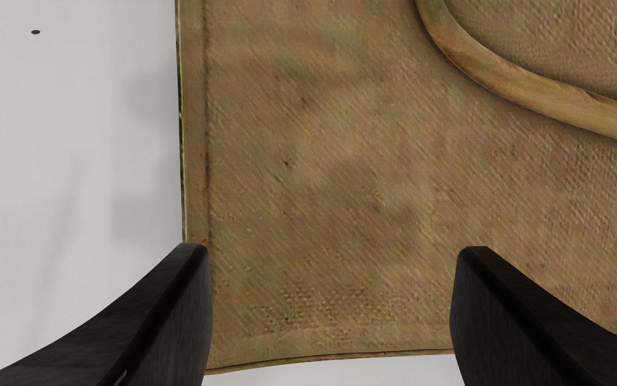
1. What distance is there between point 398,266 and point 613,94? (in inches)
~5.2in.
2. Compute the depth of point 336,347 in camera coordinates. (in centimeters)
~28.3cm.
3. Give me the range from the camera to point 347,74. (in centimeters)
~28.4cm.
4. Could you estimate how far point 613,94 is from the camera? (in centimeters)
~28.1cm.
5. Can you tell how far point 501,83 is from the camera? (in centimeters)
~27.1cm.
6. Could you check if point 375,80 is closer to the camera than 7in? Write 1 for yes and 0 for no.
0
